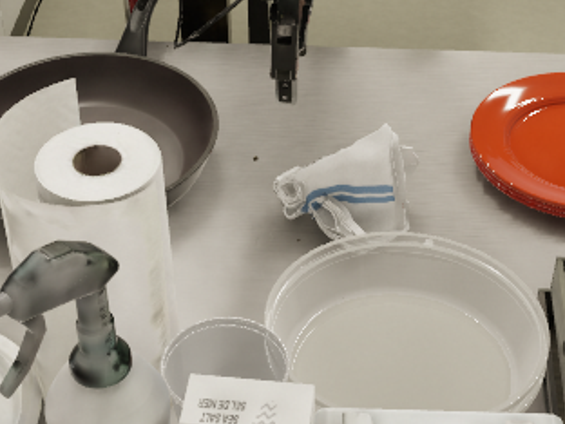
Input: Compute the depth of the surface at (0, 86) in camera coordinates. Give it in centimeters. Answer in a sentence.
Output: The distance from the camera to the surface at (0, 86) is 148 cm.
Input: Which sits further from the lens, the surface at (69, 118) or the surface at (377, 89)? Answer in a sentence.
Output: Out of the surface at (377, 89) and the surface at (69, 118), the one further from the camera is the surface at (377, 89).
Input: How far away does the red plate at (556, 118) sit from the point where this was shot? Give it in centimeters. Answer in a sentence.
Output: The red plate at (556, 118) lies at roughly 147 cm from the camera.
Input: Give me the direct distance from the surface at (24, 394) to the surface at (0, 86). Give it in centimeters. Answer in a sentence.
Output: The surface at (24, 394) and the surface at (0, 86) are 47 cm apart.
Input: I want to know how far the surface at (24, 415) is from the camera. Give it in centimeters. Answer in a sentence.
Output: In camera coordinates, the surface at (24, 415) has a depth of 113 cm.
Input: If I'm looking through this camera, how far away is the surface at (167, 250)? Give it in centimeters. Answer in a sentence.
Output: From the viewpoint of this photo, the surface at (167, 250) is 105 cm away.
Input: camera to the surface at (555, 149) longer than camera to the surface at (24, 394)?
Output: Yes.
